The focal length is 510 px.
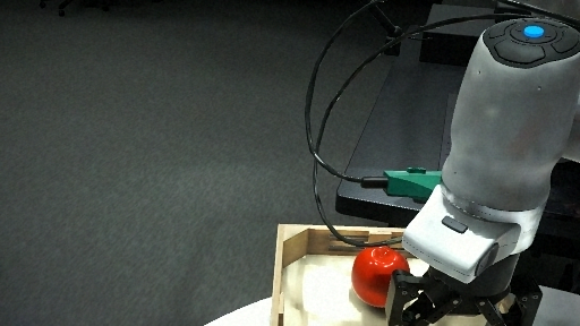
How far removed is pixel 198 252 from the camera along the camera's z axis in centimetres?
183.7

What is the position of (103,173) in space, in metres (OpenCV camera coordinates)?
(-0.832, 0.048, 2.271)

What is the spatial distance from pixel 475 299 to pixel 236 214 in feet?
5.231

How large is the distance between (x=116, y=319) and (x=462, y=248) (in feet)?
4.648

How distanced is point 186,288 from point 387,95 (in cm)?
93.7

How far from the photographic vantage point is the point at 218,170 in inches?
91.06

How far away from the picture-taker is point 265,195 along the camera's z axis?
2153mm

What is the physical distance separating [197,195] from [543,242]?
1.567m

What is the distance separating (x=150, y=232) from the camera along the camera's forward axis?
1.929 m

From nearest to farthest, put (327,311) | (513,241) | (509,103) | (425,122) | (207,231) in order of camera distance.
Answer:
(509,103) → (513,241) → (327,311) → (425,122) → (207,231)

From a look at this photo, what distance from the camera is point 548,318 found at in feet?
2.108

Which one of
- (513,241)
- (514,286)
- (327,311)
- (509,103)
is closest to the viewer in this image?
(509,103)

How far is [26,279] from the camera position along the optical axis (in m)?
1.710

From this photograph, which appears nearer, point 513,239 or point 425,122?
point 513,239

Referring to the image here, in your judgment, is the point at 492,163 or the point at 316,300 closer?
the point at 492,163

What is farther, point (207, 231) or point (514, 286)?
point (207, 231)

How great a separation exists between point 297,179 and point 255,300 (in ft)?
2.403

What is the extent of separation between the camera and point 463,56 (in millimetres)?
1413

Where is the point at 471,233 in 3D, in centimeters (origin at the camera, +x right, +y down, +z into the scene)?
(14.4, 5.6, 40.2)

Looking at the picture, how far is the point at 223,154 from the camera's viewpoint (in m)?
2.434

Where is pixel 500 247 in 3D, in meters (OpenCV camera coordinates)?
(0.168, 0.067, 0.407)

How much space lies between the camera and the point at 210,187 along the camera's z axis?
2.195 m

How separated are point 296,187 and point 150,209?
61.7 centimetres
